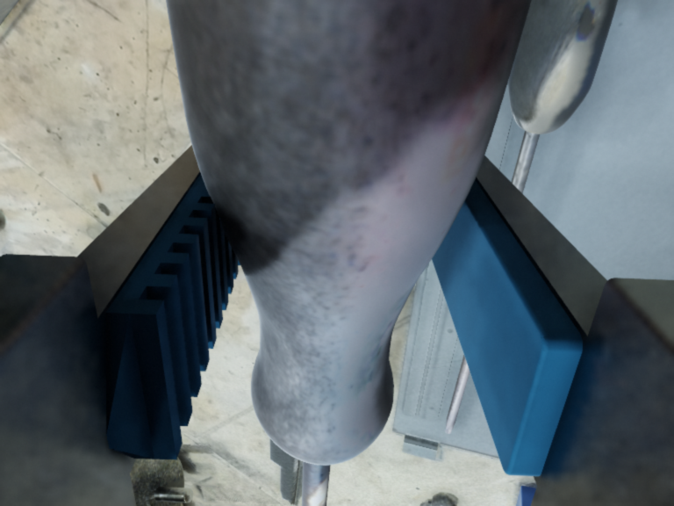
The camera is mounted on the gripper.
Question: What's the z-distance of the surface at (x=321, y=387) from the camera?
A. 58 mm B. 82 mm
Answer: B

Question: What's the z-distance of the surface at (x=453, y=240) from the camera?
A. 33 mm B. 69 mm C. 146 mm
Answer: B

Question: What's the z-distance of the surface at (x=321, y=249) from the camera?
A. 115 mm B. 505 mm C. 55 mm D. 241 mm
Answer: C

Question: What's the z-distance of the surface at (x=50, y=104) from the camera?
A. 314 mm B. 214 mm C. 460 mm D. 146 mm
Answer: B

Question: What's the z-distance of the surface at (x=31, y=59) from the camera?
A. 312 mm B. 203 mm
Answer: B

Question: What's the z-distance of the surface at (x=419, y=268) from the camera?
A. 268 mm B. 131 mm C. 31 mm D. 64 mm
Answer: D

